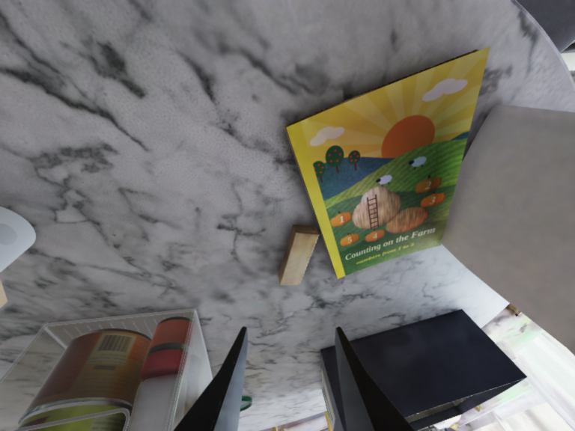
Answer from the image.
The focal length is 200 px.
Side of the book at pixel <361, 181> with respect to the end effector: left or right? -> Right for the book at pixel <361, 181>.
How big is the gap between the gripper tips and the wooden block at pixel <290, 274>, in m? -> It's 0.096 meters.
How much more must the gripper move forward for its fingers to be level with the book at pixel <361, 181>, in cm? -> About 7.2 centimeters, forward only.
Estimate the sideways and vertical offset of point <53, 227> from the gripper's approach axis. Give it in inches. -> The alignment correction needed for point <53, 227> in gripper coordinates is 7.2 inches to the left and 2.2 inches up.
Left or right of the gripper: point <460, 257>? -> Easy: right.
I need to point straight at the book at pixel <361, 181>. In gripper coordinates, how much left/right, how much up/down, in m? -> The gripper should go 0.062 meters to the right and 0.088 meters up.
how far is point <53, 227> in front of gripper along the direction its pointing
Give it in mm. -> Close to 45 millimeters.
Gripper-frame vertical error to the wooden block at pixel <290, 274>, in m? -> It's 0.012 meters down in the gripper's frame.
